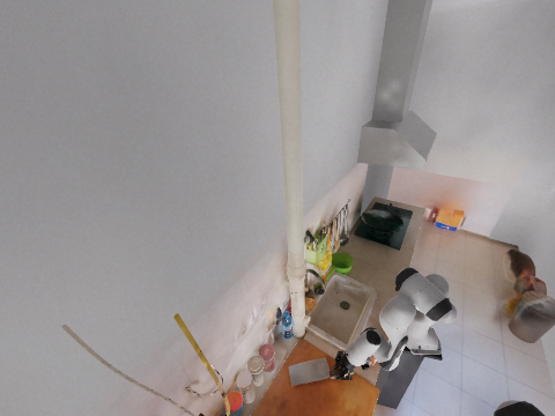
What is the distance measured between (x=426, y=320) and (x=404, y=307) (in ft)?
1.344

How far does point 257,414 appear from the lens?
1075 mm

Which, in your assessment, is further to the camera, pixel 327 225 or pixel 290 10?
pixel 327 225

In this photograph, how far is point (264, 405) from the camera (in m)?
1.102

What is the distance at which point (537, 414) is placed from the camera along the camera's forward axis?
47.3 cm

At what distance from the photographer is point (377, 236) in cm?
209.6

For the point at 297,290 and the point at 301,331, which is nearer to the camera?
the point at 297,290

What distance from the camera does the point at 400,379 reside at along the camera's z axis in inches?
56.47

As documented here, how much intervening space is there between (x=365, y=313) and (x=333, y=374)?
424mm

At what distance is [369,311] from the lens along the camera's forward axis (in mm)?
1435

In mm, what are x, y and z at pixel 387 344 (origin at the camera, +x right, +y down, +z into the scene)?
(527, 649, 1051)

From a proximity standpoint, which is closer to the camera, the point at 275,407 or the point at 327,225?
the point at 275,407

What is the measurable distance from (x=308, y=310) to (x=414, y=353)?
62.2 cm

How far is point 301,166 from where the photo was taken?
802mm

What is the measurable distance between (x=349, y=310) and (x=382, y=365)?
1.943 feet

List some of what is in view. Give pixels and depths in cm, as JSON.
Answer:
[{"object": "wok", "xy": [378, 216], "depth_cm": 222.2}, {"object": "grey bucket", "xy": [547, 314], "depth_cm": 174.6}, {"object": "white drain pipe", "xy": [293, 168], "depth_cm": 78.9}, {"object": "yellow rod", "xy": [202, 356], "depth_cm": 67.1}, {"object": "green water ladle", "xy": [341, 259], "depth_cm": 185.1}, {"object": "steel cleaver", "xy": [306, 374], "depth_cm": 118.2}]

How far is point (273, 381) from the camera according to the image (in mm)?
1179

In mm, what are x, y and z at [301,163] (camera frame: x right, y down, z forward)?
(87, -157, 796)
